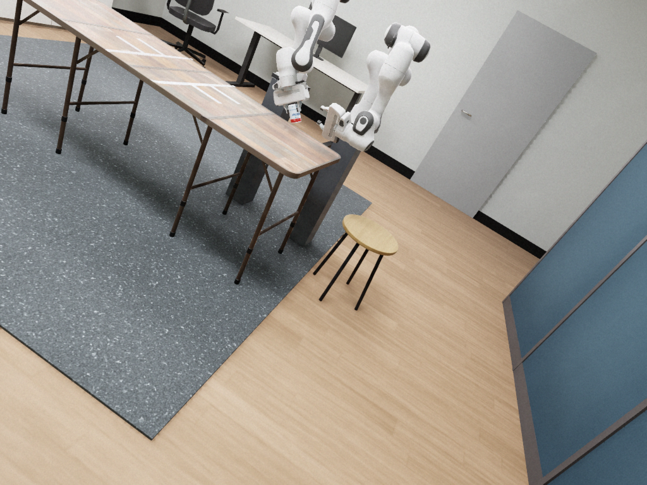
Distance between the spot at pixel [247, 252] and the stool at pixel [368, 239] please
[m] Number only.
0.63
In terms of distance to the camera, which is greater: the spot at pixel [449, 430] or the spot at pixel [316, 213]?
spot at pixel [316, 213]
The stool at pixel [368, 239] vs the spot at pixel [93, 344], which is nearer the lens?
spot at pixel [93, 344]
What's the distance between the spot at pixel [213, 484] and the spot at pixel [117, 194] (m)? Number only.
1.59
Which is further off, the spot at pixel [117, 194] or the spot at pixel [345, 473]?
spot at pixel [117, 194]
